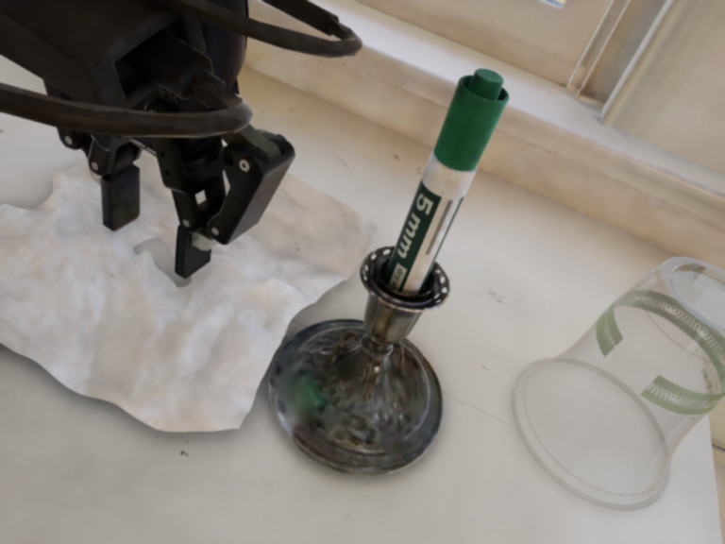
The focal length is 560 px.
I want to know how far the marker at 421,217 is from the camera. approximately 0.212 m
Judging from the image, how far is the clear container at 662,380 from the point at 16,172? approximately 0.388 m
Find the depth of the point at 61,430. approximately 0.249 m
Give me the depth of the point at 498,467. approximately 0.291 m
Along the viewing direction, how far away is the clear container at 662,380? approximately 0.251 m
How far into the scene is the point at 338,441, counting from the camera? approximately 0.268 m
